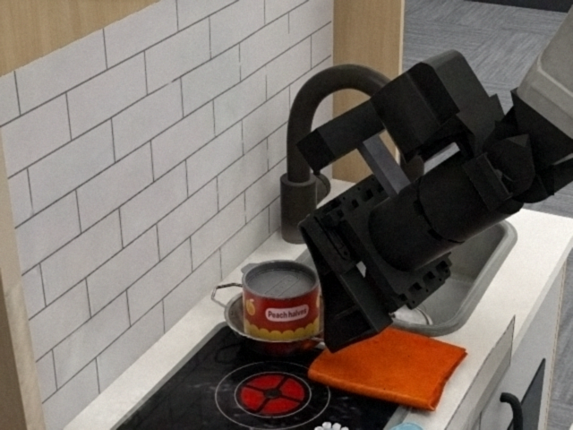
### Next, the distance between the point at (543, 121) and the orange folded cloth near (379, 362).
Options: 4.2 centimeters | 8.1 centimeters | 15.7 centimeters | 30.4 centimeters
30.4 centimeters

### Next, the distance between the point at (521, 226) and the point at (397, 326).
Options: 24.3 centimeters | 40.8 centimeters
24.3 centimeters

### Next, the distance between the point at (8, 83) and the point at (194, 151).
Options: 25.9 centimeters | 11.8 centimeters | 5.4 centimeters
25.9 centimeters

